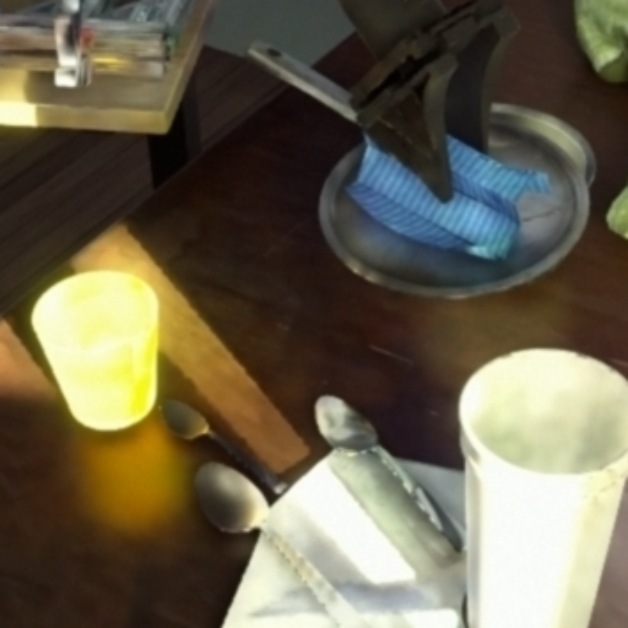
Measure how far the point at (x=15, y=349) and the tall cup seen at (x=545, y=508) are from each other. Tell me briefly.
Answer:
roughly 47.6 centimeters
I'd like the distance from the camera to the tall cup seen at (x=545, y=508). Tell me briefly.
Answer:
63.0 centimeters, roughly.
Has the blue towel seen at (x=476, y=172) got more than 200 centimeters of space between it and the camera?
Answer:
no
distance camera the point at (x=15, y=349)
Answer in a sentence.
Answer:
It's 96.3 centimeters away.
Tell me the distance from the viewpoint to the point at (x=476, y=345). Answer in a sentence.
Answer:
The point at (x=476, y=345) sits about 94.6 centimeters away.
Quick one: depth of the point at (x=73, y=85)? Answer in a sentence.
Answer:
It's about 112.3 centimeters away.
